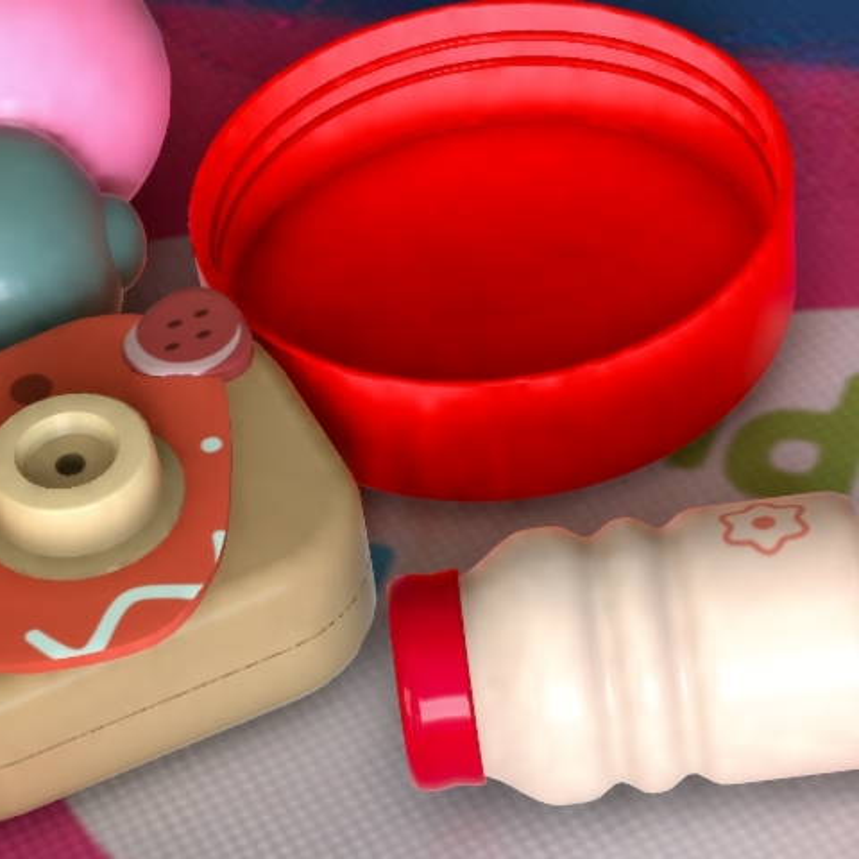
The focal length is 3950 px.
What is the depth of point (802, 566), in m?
0.362
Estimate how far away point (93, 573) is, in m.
0.383
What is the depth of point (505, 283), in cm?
43.3
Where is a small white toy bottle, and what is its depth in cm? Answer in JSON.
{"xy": [557, 657], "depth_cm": 36.2}
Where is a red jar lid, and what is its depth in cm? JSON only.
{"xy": [571, 154], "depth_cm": 44.8}
